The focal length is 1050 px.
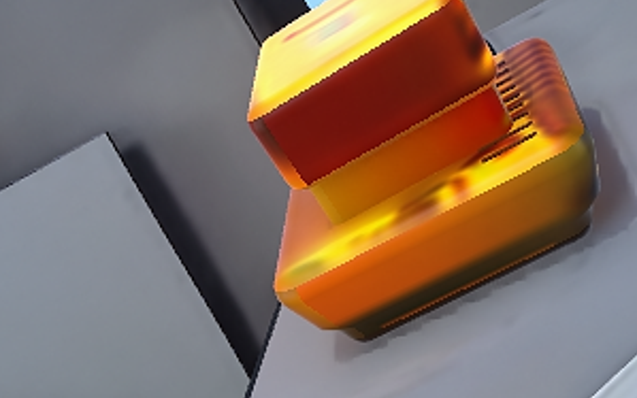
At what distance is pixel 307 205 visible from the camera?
0.42m

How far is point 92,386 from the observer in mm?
1732

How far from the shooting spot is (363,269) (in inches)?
14.42

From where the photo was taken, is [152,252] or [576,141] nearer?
[576,141]

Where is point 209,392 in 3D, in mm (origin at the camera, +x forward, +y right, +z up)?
(1676, -174, -311)

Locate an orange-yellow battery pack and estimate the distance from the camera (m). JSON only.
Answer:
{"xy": [363, 113], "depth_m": 0.361}

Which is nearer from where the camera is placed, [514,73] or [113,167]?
[514,73]

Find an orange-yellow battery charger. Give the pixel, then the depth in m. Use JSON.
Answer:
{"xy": [548, 154], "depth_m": 0.345}

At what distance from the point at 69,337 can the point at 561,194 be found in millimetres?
1473

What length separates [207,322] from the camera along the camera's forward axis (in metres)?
1.65

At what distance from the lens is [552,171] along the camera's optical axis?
0.34 metres

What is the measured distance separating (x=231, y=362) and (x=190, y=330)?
3.22 inches

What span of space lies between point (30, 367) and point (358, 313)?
1.48 meters

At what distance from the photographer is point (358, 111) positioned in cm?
36.0

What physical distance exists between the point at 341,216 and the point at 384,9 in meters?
0.07

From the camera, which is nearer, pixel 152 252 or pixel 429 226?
pixel 429 226

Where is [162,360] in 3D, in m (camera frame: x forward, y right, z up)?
(1.684, -0.251, -0.262)

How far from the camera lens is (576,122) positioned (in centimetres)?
35.2

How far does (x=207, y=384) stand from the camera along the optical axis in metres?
1.67
